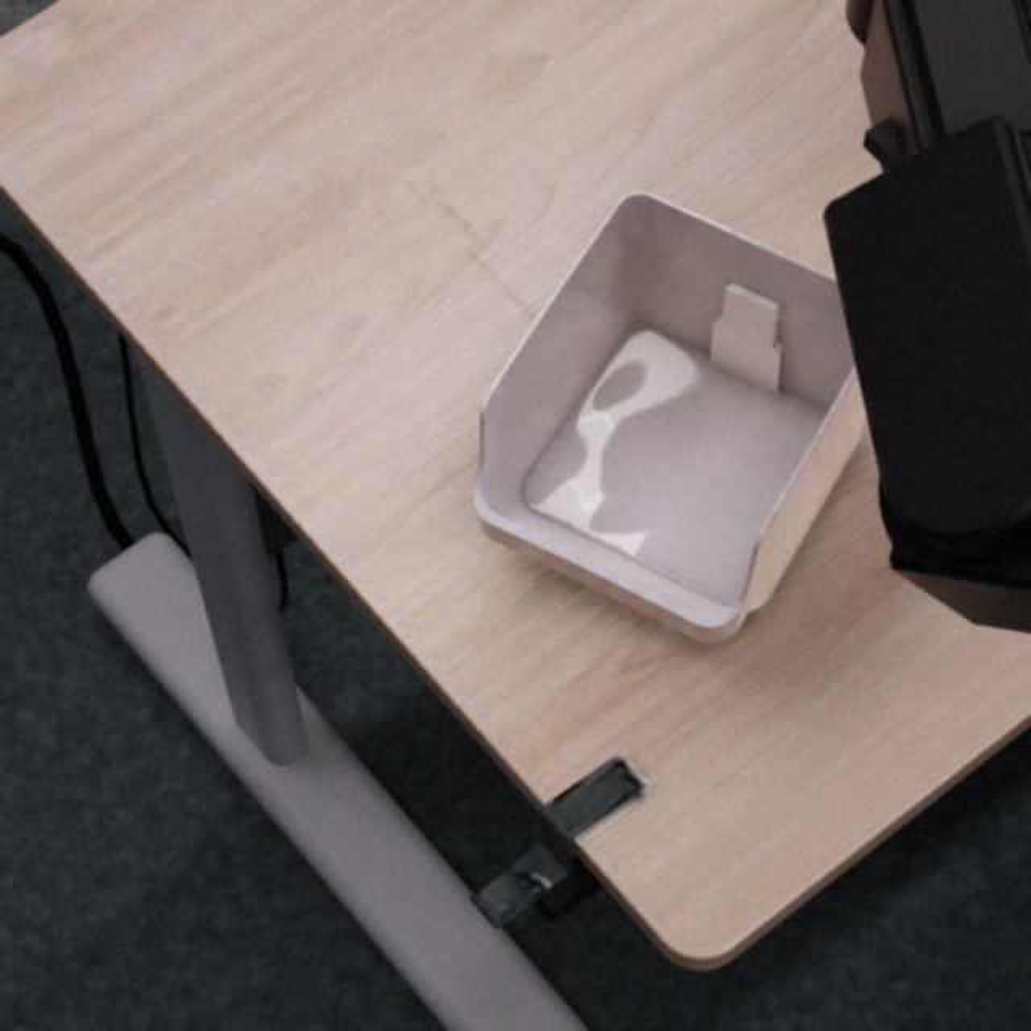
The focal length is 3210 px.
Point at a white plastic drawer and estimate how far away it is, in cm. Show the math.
Pixel: (656, 476)
Edges: (590, 586), (758, 241)
Size in the image = sqrt((758 - 590)**2 + (586 - 241)**2) = 384 px
Actual size ~ 17.0 cm
Depth = focal length * actual size / size in the image = 3210 * 17.0 / 384 = 142.1 cm
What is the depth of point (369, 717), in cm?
211.2
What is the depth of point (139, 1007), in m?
2.02
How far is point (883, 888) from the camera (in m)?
2.05
